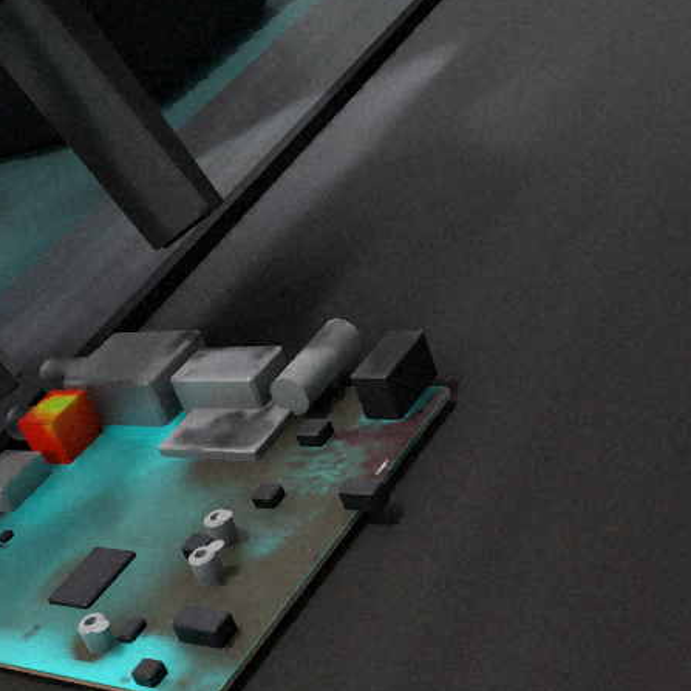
Is the point at <107, 44> less than 130 millimeters out from the lens? no
I want to know how far the point at <595, 40> is from the camera. Tell me briefly. I'd estimate 421 millimeters.
What depth does the camera see the point at <424, 115> at? Tell me briefly. 417 millimeters or so.
